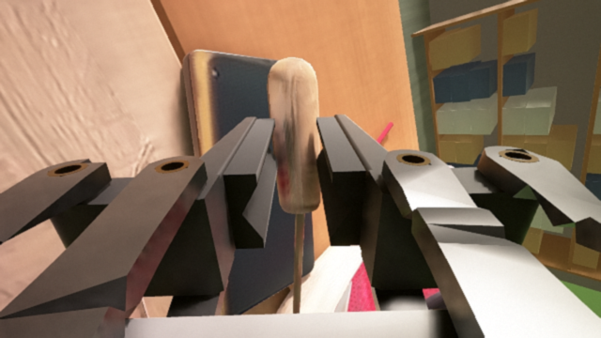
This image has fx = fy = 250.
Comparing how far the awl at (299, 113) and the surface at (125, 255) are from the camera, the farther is the awl at (299, 113).
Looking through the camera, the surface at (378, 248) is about 5.1 cm away.
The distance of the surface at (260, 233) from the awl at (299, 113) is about 5.6 cm.
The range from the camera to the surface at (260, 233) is 6.5 cm.
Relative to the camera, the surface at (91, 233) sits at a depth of 3.0 cm.
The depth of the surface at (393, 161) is 4.7 cm.
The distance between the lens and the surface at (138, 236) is 2.9 cm.
